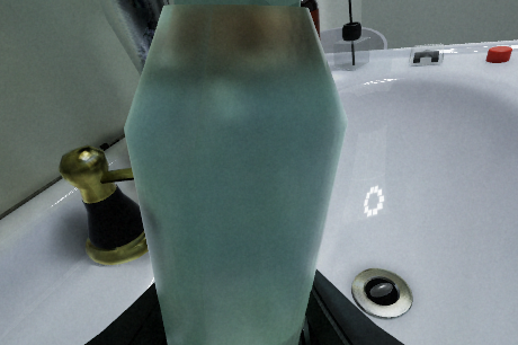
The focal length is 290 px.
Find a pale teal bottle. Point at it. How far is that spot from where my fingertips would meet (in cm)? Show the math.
Where the fingertips would meet: at (238, 283), depth ≈ 9.5 cm
Pale teal bottle: at (243, 184), depth ≈ 4.3 cm
Forward = object depth − fingertip depth = 4.3 − 9.5 = -5.2 cm
Right of the fingertips ≈ 0.3 cm
Down from the fingertips ≈ -3.2 cm
Straight-line distance = √(forward² + right² + down²) = √((-5.2)² + 0.3² + (-3.2)²) = 6.1 cm
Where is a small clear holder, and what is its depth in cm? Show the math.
Position in the image: (349, 55)
Edge pixels: (333, 45), (370, 45)
Size in pixels = 370 − 333 = 37 px
Actual size ≈ 6.3 cm
Distance = focal length × actual size ÷ size in pixels = 290 × 6.3 ÷ 37 = 49.4 cm
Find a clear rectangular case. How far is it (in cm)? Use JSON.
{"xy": [420, 59], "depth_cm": 47.6}
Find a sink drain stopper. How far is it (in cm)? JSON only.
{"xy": [377, 297], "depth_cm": 32.8}
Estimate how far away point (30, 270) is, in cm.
22.8
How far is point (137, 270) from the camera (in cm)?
23.6
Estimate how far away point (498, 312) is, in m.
0.260
